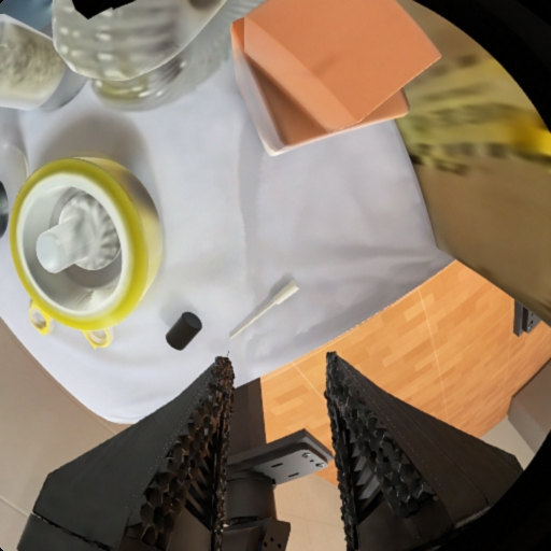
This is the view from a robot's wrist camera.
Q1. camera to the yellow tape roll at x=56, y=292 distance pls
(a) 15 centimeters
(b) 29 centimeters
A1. (a) 15 centimeters

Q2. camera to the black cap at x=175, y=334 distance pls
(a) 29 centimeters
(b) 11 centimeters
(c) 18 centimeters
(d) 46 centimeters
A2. (c) 18 centimeters

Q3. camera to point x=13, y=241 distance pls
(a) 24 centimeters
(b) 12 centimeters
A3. (b) 12 centimeters

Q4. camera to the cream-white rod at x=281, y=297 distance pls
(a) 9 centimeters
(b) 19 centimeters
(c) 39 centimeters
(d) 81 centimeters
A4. (b) 19 centimeters

